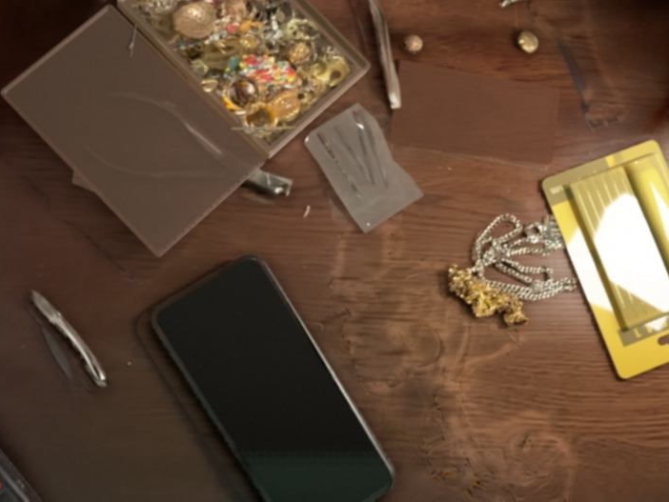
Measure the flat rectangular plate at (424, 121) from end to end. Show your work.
Actual size ~ 10.5 cm
Endpoints: (401, 101), (556, 123)
Size in pixels = sqrt((556 - 401)**2 + (123 - 101)**2) = 157 px
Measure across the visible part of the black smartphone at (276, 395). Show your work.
Actual size ~ 7.8 cm
Endpoints: (220, 431), (328, 363)
Size in pixels = sqrt((328 - 220)**2 + (431 - 363)**2) = 128 px
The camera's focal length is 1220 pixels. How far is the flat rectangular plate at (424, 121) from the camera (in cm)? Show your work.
Depth = focal length * actual size / size in pixels = 1220 * 10.5 / 157 = 81.6 cm
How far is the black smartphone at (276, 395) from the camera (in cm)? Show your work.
Depth = focal length * actual size / size in pixels = 1220 * 7.8 / 128 = 74.3 cm
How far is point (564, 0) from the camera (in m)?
0.824
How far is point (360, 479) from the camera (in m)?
0.743
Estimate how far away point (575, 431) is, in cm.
77.1
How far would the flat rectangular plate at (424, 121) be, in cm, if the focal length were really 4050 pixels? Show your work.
Depth = focal length * actual size / size in pixels = 4050 * 10.5 / 157 = 270.9 cm
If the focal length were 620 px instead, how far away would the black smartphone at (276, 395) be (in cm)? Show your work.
Depth = focal length * actual size / size in pixels = 620 * 7.8 / 128 = 37.8 cm
